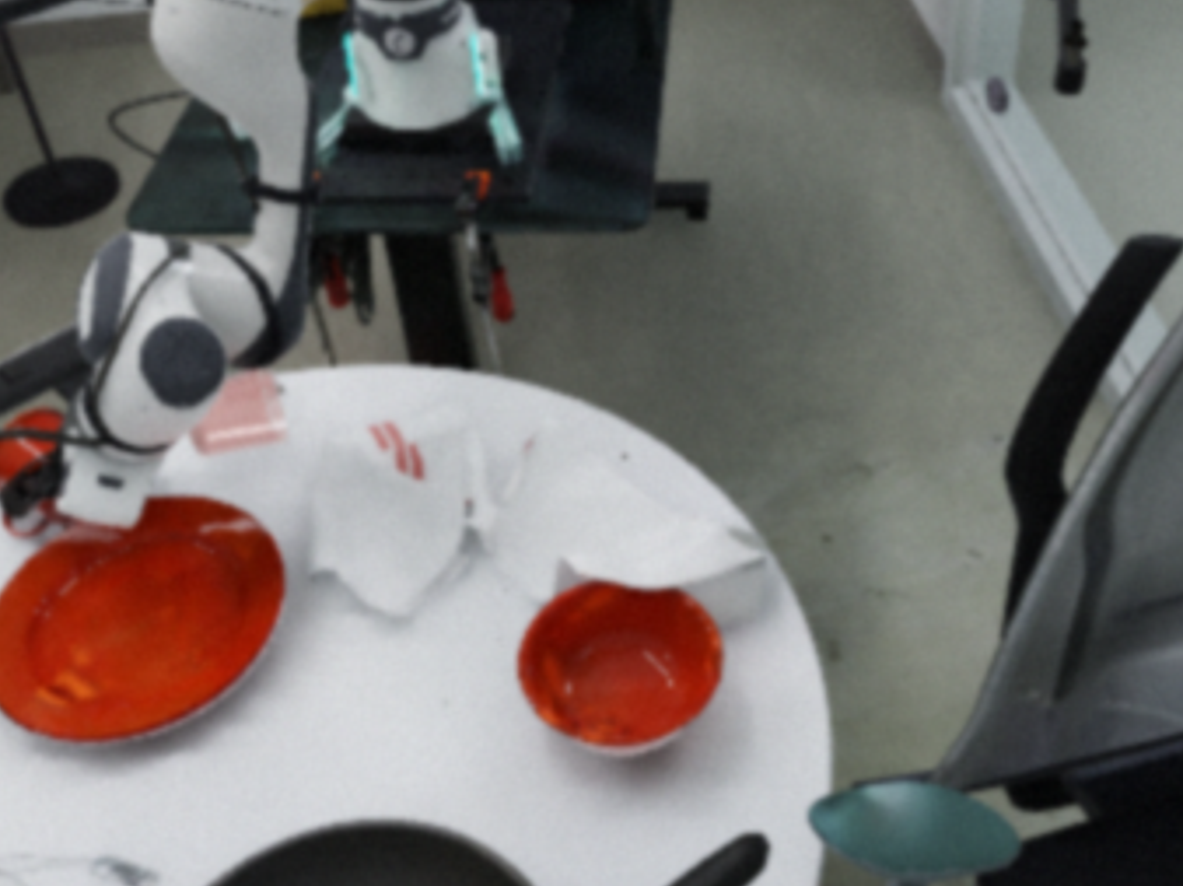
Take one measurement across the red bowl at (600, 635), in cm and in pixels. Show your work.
Real span ≈ 16.4 cm
Opposite edges: (518, 658), (720, 679)
Span in pixels = √((720 − 518)² + (679 − 658)²) = 203 px
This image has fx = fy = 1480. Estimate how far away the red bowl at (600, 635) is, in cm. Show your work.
Distance = focal length × real span / span in pixels = 1480 × 16.4 / 203 = 119.6 cm
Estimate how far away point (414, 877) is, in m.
1.100
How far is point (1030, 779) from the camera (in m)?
1.401
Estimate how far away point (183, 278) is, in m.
1.209
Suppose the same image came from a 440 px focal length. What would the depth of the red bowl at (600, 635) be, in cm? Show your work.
Distance = focal length × real span / span in pixels = 440 × 16.4 / 203 = 35.5 cm
